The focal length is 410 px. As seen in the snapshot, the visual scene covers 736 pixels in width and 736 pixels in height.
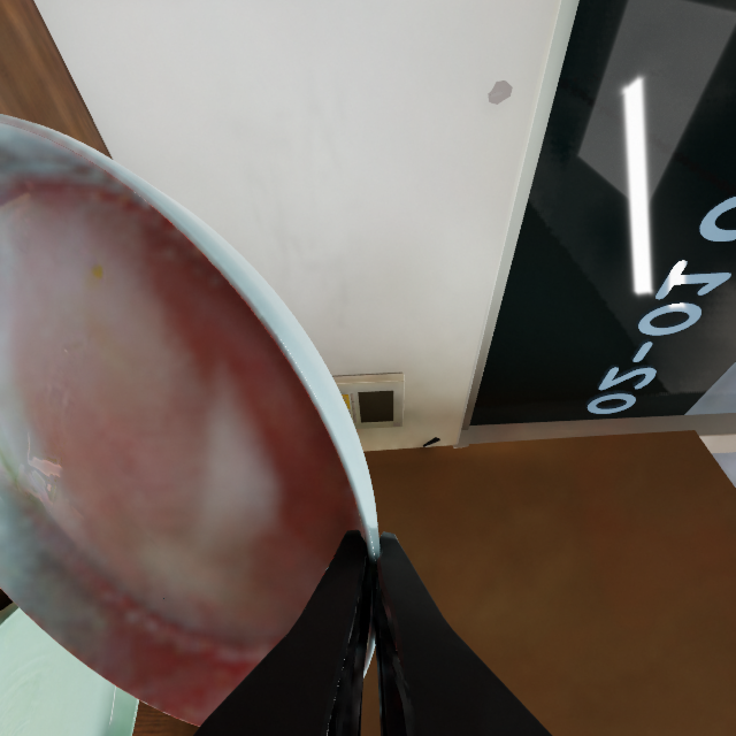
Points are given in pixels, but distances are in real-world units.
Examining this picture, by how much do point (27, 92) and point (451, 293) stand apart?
1.300ft

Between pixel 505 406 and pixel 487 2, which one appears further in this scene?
pixel 505 406

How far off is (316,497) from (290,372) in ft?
0.114

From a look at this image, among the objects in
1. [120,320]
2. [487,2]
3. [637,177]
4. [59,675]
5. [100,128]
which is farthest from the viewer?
[637,177]

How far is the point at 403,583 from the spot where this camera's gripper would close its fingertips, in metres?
0.027

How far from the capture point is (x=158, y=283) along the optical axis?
0.100 metres

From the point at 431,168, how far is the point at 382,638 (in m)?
0.385

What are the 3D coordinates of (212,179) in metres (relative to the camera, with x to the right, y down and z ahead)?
(-0.142, -0.171, 0.371)

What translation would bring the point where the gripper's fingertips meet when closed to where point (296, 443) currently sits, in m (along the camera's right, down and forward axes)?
(-0.019, -0.024, 0.008)

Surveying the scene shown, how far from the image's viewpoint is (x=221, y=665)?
0.148m

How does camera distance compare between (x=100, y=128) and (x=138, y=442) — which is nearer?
(x=138, y=442)

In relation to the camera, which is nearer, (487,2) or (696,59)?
(487,2)

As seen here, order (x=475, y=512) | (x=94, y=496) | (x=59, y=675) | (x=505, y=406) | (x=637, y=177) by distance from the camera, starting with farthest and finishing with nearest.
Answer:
(x=505, y=406) > (x=475, y=512) > (x=637, y=177) > (x=59, y=675) > (x=94, y=496)

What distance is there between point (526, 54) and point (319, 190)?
0.194m

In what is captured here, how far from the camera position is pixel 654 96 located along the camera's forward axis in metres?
0.364

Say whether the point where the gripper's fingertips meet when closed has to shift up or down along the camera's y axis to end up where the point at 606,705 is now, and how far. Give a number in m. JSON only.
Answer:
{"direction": "down", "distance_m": 0.369}

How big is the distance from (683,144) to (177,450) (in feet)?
1.694

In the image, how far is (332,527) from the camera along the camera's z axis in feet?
0.353

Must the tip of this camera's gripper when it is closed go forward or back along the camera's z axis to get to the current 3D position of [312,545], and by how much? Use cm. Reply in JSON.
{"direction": "forward", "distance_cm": 2.0}

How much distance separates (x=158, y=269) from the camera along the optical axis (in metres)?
0.098

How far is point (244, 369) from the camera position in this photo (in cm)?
9.9

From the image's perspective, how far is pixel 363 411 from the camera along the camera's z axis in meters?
0.627

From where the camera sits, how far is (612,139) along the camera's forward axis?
0.391 metres

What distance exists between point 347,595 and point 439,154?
0.377 meters

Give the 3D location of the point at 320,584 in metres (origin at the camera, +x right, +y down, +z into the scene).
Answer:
(-0.008, 0.036, 0.068)

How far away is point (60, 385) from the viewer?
131mm

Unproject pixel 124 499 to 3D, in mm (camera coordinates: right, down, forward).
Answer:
(-84, 45, 141)
